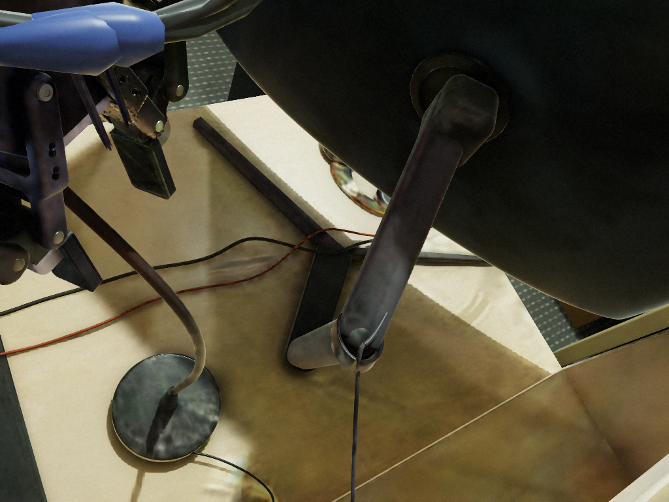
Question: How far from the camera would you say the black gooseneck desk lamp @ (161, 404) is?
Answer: Roughly 604 mm

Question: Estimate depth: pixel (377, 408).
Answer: Roughly 724 mm

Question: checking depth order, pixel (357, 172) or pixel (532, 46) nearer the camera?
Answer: Pixel (532, 46)

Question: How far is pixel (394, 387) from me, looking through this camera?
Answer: Roughly 745 mm

